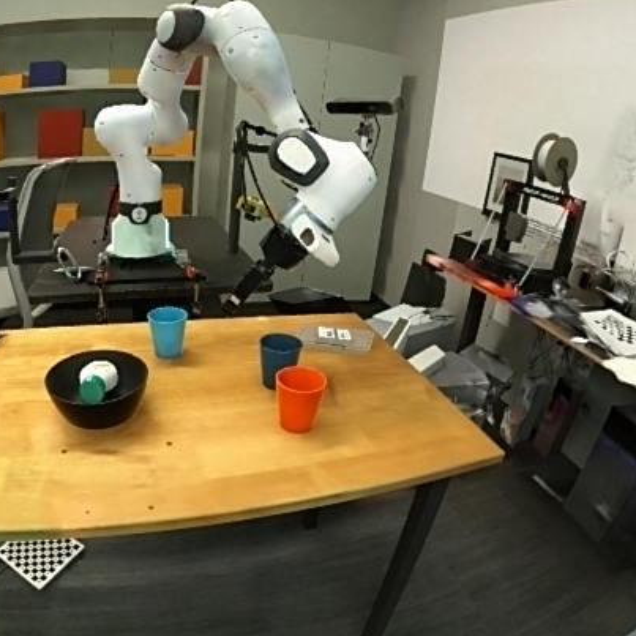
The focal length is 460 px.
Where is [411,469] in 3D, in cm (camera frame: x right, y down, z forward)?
(13.9, 22.4, 65.1)

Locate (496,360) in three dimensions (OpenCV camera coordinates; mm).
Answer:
(787, 182, 1924)

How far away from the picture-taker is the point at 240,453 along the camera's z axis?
642 millimetres

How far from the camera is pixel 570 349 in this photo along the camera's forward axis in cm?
189.7

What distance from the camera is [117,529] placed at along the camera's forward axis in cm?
48.0

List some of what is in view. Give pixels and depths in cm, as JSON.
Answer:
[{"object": "light blue cup", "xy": [168, 324], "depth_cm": 82.7}, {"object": "filament printer", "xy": [512, 267], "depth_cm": 166.6}, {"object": "orange cup", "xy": [303, 400], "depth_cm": 66.9}]

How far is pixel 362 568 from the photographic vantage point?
127.5 cm

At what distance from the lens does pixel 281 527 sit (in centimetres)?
140.2

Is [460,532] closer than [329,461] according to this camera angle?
No

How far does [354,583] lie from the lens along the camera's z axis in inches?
48.07

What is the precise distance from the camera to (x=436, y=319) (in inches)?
83.70

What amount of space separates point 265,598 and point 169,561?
31.6cm

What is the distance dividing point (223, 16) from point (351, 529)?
1.482 metres

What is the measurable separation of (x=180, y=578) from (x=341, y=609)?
477 mm

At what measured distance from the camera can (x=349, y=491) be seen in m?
0.596

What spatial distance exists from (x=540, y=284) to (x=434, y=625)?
121.9 centimetres

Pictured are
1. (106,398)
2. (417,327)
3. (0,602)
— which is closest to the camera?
(106,398)

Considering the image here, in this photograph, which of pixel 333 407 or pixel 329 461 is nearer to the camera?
pixel 329 461
